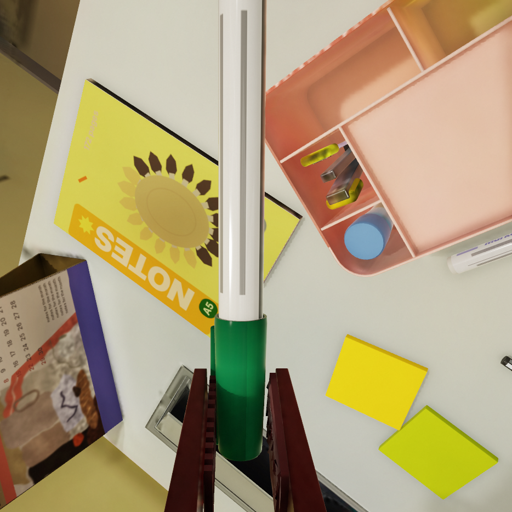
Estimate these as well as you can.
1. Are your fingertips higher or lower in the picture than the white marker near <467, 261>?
lower
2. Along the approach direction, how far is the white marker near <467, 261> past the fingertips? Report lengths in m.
0.225
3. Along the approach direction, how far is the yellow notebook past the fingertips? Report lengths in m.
0.365
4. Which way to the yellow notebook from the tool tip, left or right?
left
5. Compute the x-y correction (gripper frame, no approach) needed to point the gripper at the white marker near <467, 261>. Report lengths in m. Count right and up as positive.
[0.172, -0.048]
